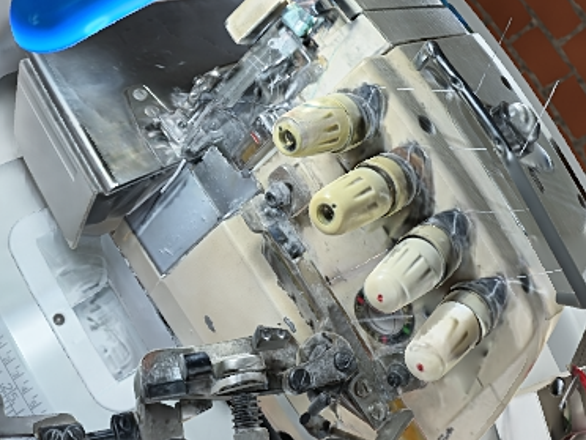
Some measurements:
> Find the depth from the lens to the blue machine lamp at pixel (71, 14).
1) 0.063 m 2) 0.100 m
2
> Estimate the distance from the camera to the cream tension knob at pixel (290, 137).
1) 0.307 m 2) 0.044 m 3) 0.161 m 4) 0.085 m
3
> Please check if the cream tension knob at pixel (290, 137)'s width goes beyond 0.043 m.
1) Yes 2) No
2
